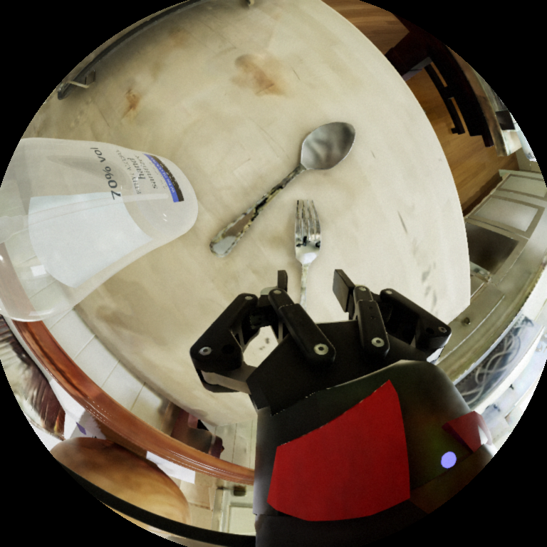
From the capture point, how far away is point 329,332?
0.090 metres

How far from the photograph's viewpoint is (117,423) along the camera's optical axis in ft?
0.468

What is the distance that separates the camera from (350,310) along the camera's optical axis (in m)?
0.133

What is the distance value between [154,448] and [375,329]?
314 mm

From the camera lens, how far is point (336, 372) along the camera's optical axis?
6.7 centimetres

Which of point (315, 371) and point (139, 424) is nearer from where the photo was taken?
point (315, 371)

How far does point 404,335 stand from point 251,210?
170 millimetres

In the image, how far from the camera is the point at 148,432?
0.169 meters

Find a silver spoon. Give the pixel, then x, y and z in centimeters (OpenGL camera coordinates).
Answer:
(327, 143), at (5.3, 12.8, -16.1)

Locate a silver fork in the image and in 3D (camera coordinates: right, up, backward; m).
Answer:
[305, 247], at (0.031, 0.026, -0.193)

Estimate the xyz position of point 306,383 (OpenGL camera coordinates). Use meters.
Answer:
(0.012, -0.040, -0.064)

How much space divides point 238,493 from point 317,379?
0.610 metres

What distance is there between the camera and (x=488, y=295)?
452 millimetres

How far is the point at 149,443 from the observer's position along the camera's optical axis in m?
0.159

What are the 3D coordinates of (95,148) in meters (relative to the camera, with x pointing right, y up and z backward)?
(-0.101, 0.071, -0.063)

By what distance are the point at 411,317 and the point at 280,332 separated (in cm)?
7.9

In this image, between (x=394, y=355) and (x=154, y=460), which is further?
(x=154, y=460)

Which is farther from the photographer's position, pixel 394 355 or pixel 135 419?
pixel 135 419

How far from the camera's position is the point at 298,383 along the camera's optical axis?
0.064 meters
